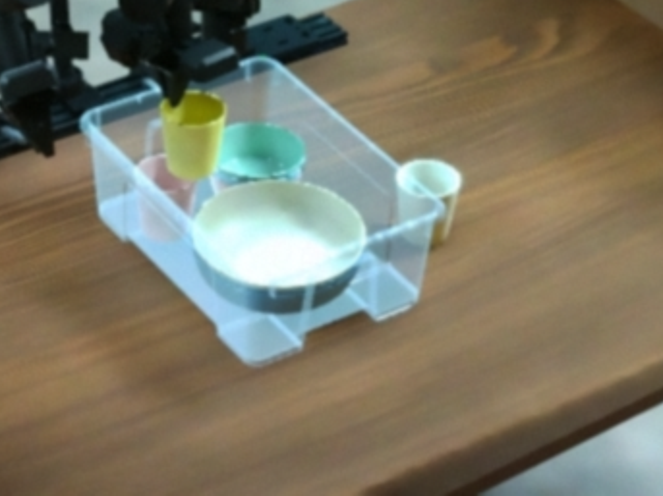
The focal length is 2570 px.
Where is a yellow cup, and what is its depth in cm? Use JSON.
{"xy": [190, 137], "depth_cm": 294.7}
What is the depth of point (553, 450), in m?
2.821
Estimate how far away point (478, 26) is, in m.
3.535
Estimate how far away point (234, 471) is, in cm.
273.6
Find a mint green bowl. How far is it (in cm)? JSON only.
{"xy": [263, 155], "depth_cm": 317.6}
